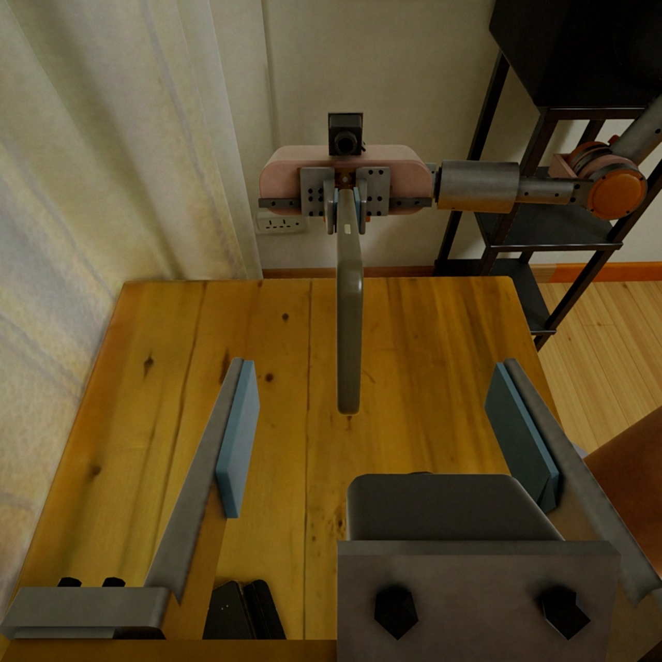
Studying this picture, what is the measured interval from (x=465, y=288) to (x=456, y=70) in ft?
1.701

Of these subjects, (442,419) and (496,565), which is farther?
(442,419)

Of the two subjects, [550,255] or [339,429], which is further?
[550,255]

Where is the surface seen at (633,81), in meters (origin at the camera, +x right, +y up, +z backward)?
(0.416, 0.343, -0.584)

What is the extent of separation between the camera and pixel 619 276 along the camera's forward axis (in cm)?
135.2

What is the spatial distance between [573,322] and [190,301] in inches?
45.16

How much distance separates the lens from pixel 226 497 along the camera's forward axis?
0.110 meters

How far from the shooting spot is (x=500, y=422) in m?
0.134

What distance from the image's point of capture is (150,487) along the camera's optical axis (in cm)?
44.8

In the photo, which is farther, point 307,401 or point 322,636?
point 307,401

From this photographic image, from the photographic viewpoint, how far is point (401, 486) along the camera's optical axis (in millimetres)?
54

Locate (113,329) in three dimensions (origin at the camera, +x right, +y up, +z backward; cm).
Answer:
(-29.1, 0.2, -56.7)

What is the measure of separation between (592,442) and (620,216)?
2.472ft

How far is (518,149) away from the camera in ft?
3.257

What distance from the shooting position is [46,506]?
1.433 ft

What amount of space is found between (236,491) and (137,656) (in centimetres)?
4.7

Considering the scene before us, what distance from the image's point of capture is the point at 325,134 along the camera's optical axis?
948 mm

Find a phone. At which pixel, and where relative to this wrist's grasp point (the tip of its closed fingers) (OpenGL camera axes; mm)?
[349, 355], offset (-6, 8, -40)
